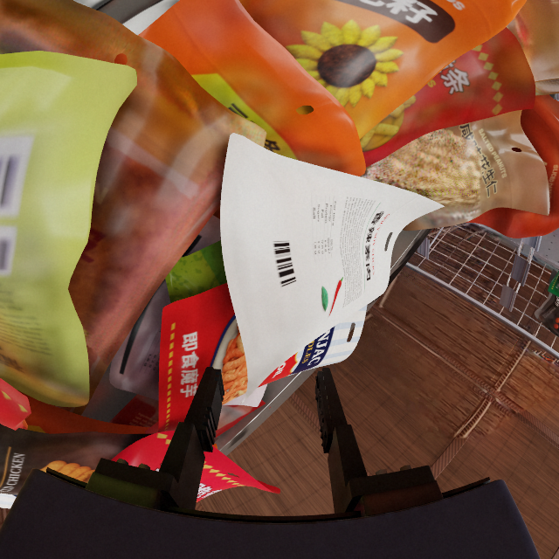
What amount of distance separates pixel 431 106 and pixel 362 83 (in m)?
0.08

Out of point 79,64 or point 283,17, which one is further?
point 283,17

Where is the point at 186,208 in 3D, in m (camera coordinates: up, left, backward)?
(0.033, 0.043, -0.123)

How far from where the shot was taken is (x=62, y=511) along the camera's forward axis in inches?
1.59

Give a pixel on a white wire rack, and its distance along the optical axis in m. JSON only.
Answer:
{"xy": [544, 252], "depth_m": 0.647}

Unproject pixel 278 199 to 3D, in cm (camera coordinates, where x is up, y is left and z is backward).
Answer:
(3.9, 0.1, -13.5)

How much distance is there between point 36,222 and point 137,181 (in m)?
0.05

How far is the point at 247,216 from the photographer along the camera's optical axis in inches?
4.94

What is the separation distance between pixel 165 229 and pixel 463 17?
201 mm

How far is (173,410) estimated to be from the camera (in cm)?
15.5

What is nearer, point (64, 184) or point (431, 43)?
point (64, 184)

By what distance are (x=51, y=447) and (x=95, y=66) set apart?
6.97 inches

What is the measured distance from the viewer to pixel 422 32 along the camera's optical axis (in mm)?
102

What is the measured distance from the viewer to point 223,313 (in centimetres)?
16.0

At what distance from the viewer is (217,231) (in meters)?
0.19

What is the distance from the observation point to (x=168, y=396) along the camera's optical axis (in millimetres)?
146

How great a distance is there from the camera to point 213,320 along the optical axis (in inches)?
6.02

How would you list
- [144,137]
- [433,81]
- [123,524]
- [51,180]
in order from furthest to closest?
[433,81] → [144,137] → [51,180] → [123,524]
